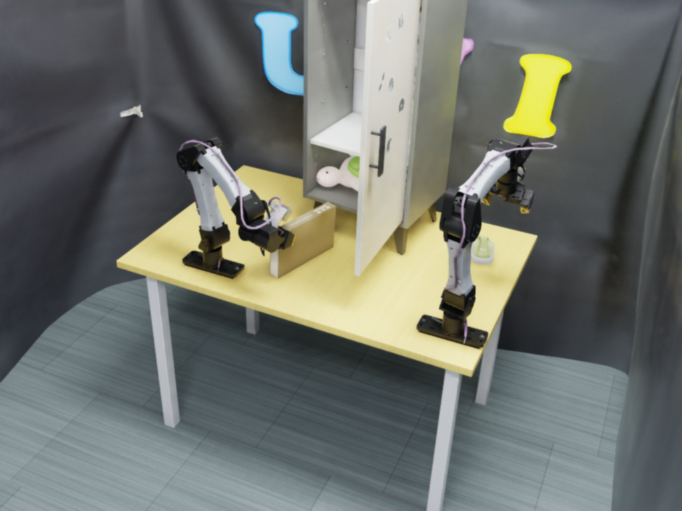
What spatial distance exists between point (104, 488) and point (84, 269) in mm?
1147

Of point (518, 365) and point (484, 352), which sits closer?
point (484, 352)

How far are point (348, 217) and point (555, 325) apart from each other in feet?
3.51

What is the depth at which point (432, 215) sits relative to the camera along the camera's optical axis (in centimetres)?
276.1

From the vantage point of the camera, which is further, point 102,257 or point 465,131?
point 102,257

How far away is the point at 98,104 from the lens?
297.5 centimetres

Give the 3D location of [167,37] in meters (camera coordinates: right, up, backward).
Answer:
(-0.654, 0.823, -2.926)

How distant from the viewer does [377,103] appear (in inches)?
79.65

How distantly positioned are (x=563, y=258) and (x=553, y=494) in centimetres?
89.9

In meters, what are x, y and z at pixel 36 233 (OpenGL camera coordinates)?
(-1.202, 0.086, -3.067)

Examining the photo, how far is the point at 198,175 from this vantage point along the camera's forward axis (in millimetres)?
2320

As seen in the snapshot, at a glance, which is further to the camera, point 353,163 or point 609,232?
point 609,232

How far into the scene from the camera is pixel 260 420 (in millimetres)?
2975

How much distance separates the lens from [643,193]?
8.961 feet

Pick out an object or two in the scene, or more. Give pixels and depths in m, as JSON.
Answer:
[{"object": "book", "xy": [282, 262], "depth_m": 2.444}]

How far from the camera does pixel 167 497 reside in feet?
8.71

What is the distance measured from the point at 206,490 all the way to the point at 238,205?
1074 mm

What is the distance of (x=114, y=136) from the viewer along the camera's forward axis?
3103 mm
